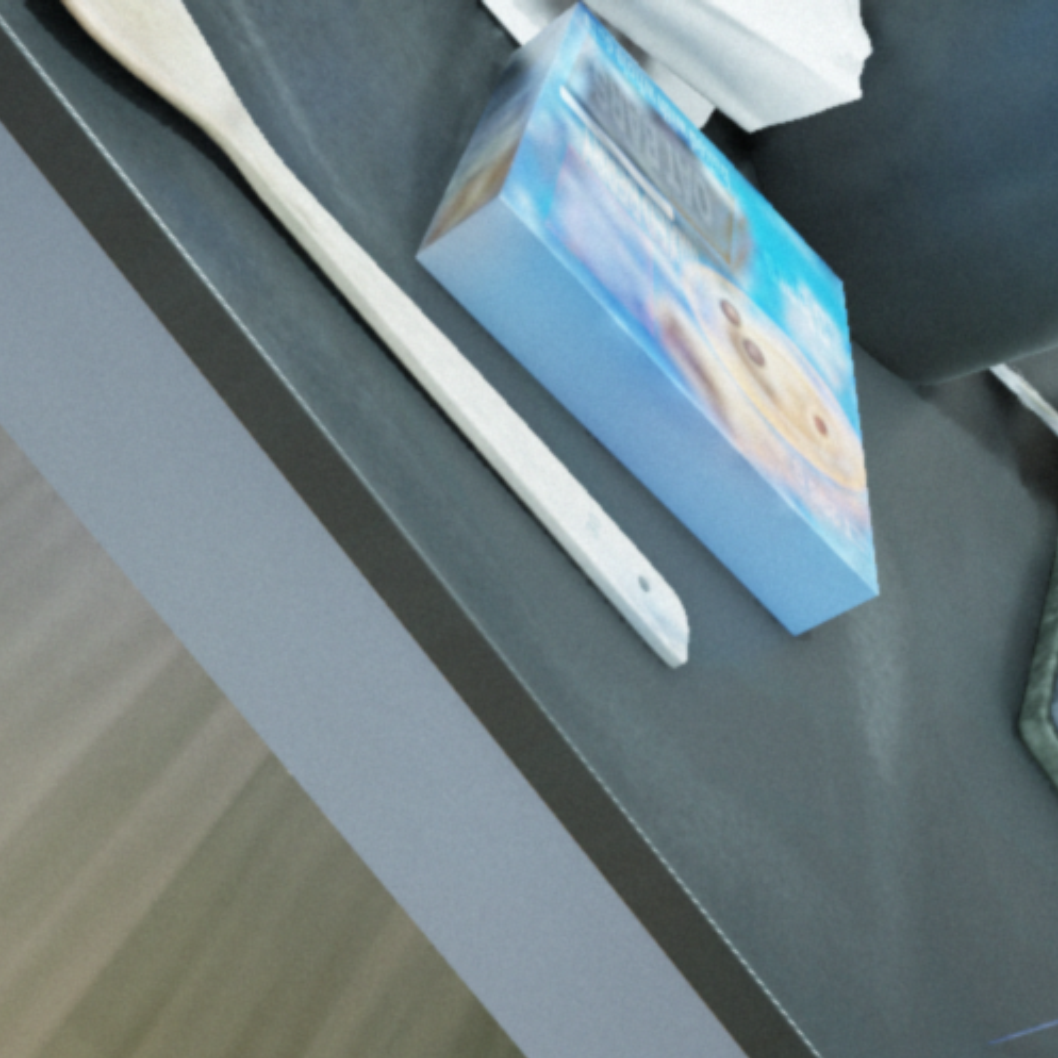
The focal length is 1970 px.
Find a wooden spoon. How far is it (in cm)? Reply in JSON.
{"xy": [147, 45], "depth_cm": 54.5}
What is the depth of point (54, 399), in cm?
60.0
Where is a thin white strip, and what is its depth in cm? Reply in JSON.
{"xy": [1046, 414], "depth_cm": 93.9}
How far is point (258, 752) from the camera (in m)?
1.599
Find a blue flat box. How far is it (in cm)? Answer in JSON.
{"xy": [588, 218], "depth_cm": 63.3}
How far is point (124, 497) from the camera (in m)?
0.610
